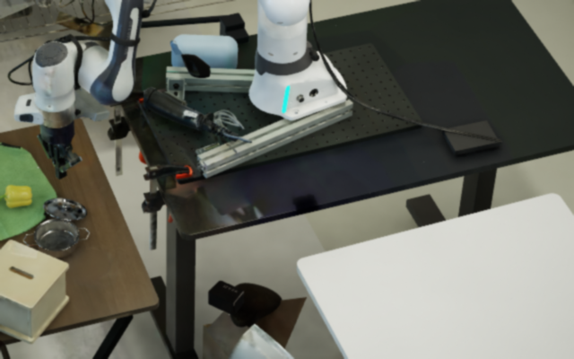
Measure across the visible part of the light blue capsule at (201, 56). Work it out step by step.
Actual size ~ 15.5 cm
Opposite edges: (171, 56), (237, 56)
Apparent size = 237 - 171 = 66 px
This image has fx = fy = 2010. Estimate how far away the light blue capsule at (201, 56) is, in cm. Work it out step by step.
Distance from the camera = focal length * actual size / apparent size = 2010 * 15.5 / 66 = 472.0 cm
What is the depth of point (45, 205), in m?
4.471
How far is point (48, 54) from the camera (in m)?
4.220
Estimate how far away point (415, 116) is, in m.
4.648
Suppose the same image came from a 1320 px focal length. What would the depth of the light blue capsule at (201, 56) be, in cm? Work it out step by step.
Distance from the camera = focal length * actual size / apparent size = 1320 * 15.5 / 66 = 310.0 cm
